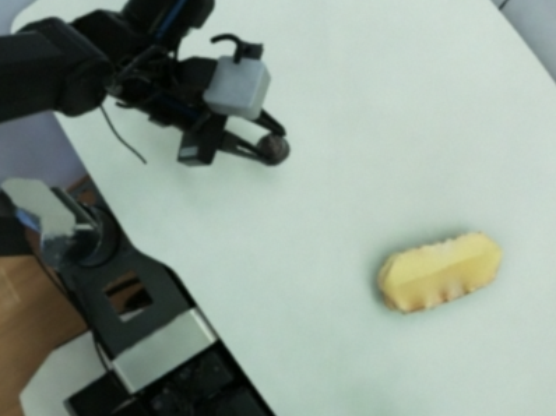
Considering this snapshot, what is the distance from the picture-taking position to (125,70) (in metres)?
0.31

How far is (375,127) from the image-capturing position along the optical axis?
580 millimetres

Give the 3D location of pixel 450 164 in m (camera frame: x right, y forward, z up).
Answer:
(0.217, 0.577, 0.054)

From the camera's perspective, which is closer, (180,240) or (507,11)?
(180,240)

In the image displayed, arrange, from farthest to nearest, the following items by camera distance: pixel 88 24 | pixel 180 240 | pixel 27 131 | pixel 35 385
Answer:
pixel 35 385 > pixel 27 131 > pixel 180 240 > pixel 88 24

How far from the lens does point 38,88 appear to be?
10.78 inches

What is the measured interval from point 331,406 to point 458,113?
397 mm

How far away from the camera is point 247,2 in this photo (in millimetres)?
598

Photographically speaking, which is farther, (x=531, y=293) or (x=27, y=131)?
(x=27, y=131)

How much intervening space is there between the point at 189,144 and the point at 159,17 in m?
0.13

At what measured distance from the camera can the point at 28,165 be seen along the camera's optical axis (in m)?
1.03

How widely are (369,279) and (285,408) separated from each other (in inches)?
7.16

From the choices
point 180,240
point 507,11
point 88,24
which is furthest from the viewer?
point 507,11

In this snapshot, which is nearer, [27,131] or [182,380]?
[182,380]

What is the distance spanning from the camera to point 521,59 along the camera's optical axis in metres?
0.60

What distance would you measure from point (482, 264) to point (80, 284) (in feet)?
1.74

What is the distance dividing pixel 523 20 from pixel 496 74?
0.306 ft

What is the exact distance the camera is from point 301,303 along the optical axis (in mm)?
553

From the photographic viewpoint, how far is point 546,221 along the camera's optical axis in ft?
1.88

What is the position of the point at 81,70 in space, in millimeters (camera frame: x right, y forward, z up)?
(-132, 297, 93)

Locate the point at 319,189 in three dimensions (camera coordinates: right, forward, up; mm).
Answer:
(49, 569, 22)

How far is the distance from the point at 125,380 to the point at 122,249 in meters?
0.18

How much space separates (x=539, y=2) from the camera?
1.731 ft
